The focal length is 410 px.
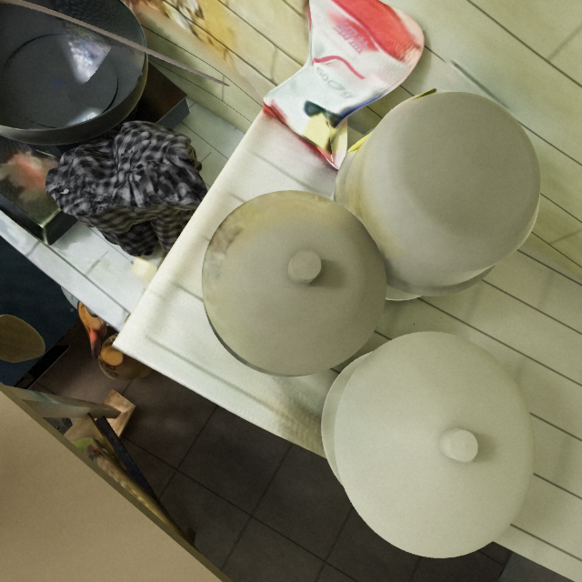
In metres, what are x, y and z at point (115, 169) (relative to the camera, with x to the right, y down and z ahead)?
(-0.261, -0.181, 0.616)

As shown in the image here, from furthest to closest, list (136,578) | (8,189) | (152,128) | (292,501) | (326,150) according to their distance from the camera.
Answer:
(292,501) → (8,189) → (152,128) → (326,150) → (136,578)

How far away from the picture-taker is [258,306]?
1.272ft

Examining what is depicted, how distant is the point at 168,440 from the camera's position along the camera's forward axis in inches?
56.12

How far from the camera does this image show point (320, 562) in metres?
1.420

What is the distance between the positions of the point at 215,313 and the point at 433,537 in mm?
305

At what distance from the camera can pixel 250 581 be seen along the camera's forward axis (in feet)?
4.511

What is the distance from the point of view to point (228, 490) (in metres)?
1.422

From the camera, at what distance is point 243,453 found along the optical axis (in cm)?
145.4

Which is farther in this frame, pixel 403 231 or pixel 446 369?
pixel 446 369

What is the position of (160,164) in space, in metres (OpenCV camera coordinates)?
(-0.185, -0.180, 0.587)

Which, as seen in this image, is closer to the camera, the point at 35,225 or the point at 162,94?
the point at 35,225

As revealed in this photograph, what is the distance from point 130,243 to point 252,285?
1.356 ft

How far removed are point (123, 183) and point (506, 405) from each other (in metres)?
0.566

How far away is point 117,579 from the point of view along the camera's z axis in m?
0.386

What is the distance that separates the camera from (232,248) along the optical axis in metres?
0.403

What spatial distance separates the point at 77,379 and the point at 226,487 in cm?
63.3
